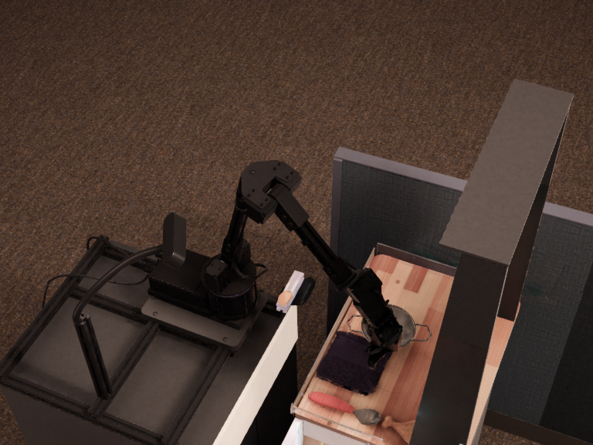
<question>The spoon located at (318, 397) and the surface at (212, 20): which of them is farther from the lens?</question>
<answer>surface at (212, 20)</answer>
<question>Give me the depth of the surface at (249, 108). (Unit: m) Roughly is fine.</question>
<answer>2.9</answer>
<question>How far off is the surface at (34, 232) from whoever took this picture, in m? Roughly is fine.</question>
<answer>2.6</answer>
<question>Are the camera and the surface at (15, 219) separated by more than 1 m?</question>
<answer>Yes.</answer>
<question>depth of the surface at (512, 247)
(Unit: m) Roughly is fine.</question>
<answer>1.1</answer>
